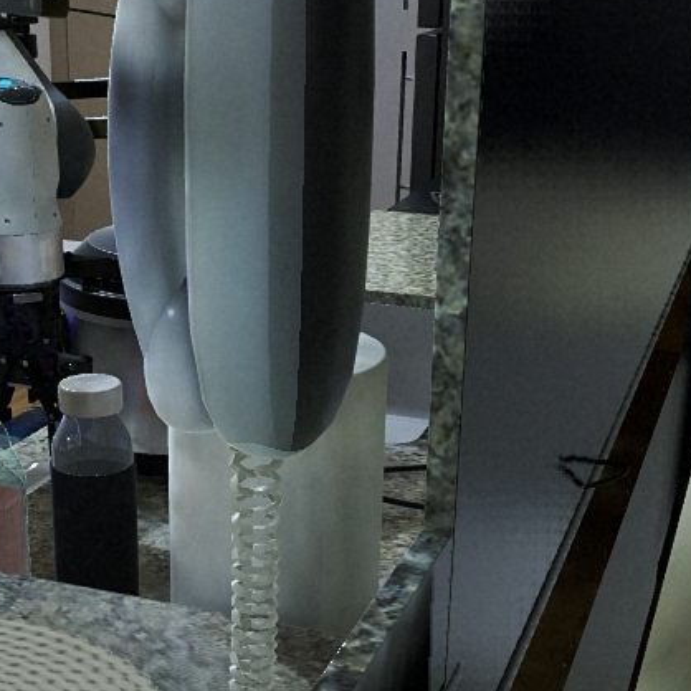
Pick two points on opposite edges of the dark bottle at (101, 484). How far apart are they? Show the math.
Real size ~ 6.8 cm
Edges: (51, 486), (136, 484)
Apparent size = sqrt((136 - 51)**2 + (486 - 484)**2) = 85 px
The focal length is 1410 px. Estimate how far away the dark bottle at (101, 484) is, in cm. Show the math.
Depth = focal length * real size / apparent size = 1410 * 6.8 / 85 = 112.8 cm
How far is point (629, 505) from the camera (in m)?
2.069
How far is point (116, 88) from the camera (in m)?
0.516
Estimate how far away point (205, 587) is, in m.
1.018
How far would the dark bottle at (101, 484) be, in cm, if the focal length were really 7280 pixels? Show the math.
Depth = focal length * real size / apparent size = 7280 * 6.8 / 85 = 582.4 cm
